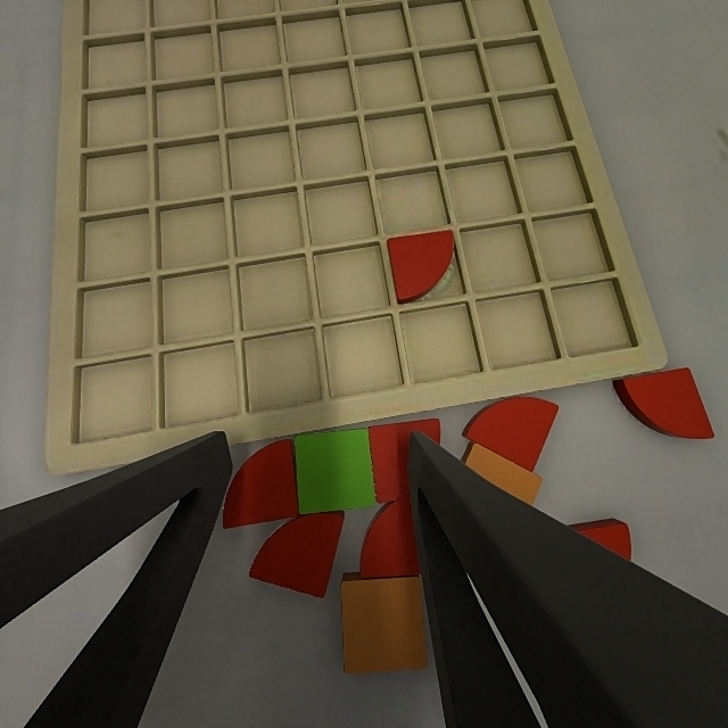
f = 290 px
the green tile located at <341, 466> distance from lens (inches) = 4
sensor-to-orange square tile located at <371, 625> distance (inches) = 3
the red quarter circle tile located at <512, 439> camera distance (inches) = 4
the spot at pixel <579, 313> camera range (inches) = 4
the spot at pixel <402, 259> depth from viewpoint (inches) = 4
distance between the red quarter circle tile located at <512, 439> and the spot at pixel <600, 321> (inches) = 2
